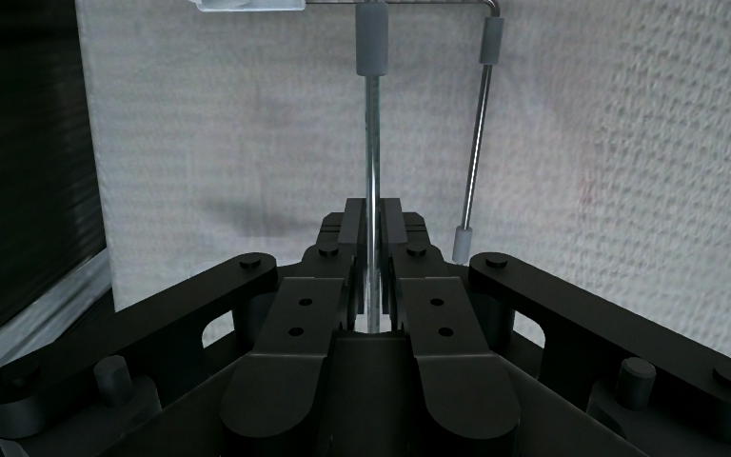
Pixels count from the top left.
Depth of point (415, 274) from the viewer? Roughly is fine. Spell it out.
Four inches.
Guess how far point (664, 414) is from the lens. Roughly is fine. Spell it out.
Three inches.
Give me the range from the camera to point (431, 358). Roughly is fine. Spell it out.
Three inches.
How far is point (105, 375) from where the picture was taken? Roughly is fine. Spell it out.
Three inches.
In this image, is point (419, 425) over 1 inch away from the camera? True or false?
True.
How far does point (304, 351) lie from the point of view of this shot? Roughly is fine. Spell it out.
Three inches.
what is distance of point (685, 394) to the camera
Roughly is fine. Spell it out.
Three inches.
